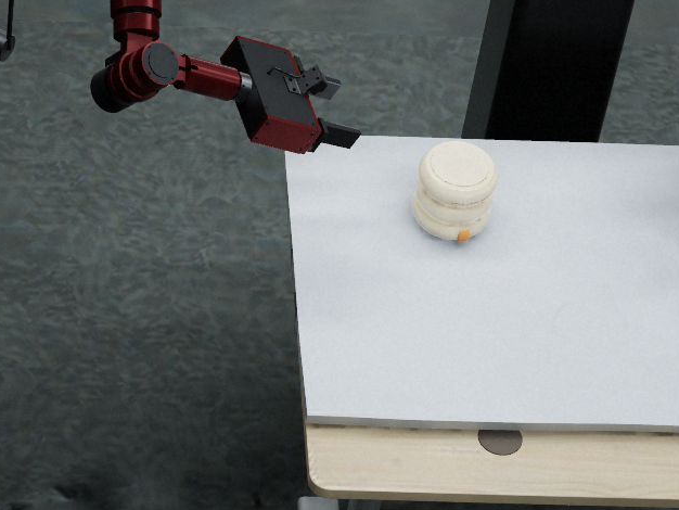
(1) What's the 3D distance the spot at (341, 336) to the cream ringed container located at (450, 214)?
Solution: 0.23 meters
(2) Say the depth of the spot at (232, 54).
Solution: 4.14 meters
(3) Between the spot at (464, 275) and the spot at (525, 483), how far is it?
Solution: 0.33 meters
